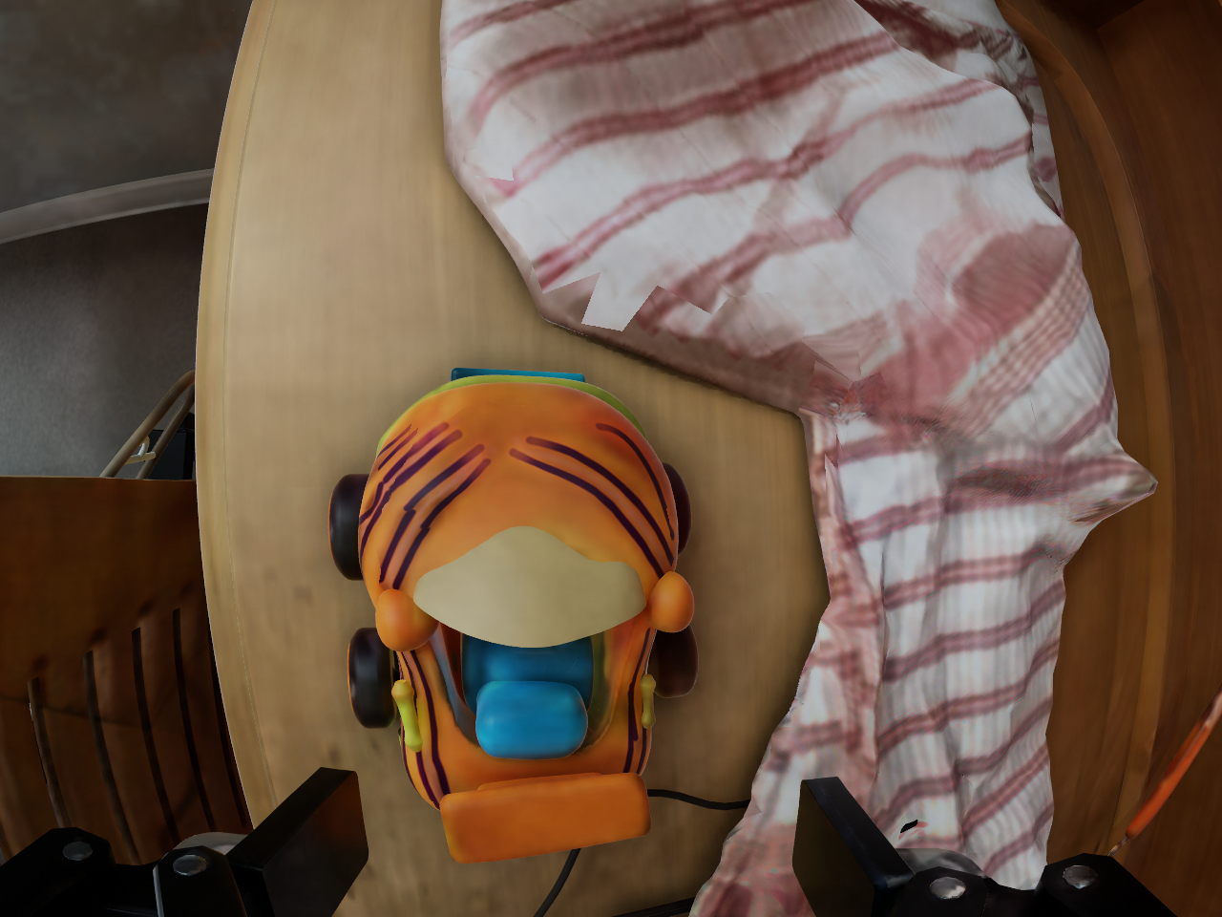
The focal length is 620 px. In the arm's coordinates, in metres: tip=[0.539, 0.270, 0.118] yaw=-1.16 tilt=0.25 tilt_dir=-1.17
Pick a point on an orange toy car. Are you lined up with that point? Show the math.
Orange toy car: at (519, 671)
Going straight down, the gripper lands at: (560, 758)
Offset right in the image ≈ -0.008 m
Offset up in the image ≈ 0.020 m
Image right, in the arm's axes = (cos(yaw), sin(yaw)) = (cos(-1.16), sin(-1.16)) = (0.399, -0.917)
Image up, in the arm's axes = (-sin(yaw), cos(yaw)) = (0.917, 0.399)
Move = offset right × image right + offset up × image up = -0.008 × (0.399, -0.917) + 0.020 × (0.917, 0.399) = (0.015, 0.015) m
Target = tip + move = (0.539, 0.270) + (0.015, 0.015) = (0.554, 0.285) m
Length of the move = √(0.015² + 0.015²) = 0.021 m
Lined up (within 0.02 m)? 0.021 ≥ 0.02, so no
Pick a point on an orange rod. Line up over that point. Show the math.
Orange rod: at (1196, 742)
Going straight down, the gripper lands at: (560, 758)
Offset right in the image ≈ 0.309 m
Offset up in the image ≈ -0.070 m (measured parallel to the ground, though from here the point appears above the landing spot)
Image right, in the arm's axes = (cos(yaw), sin(yaw)) = (cos(-1.16), sin(-1.16)) = (0.399, -0.917)
Image up, in the arm's axes = (-sin(yaw), cos(yaw)) = (0.917, 0.399)
Move = offset right × image right + offset up × image up = 0.309 × (0.399, -0.917) + (-0.070) × (0.917, 0.399) = (0.059, -0.311) m
Target = tip + move = (0.539, 0.270) + (0.059, -0.311) = (0.598, -0.041) m
Length of the move = √(0.059² + (-0.311)²) = 0.317 m
Lined up before the move (within 0.02 m)? 0.317 ≥ 0.02, so no
